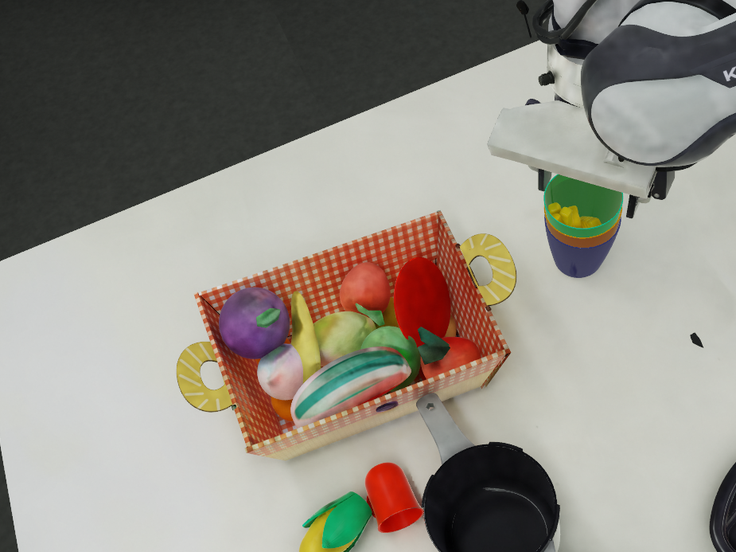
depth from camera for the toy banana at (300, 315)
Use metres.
0.826 m or so.
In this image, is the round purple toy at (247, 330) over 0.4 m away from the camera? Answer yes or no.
yes
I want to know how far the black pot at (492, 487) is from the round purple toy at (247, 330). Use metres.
Best guess: 0.278 m.
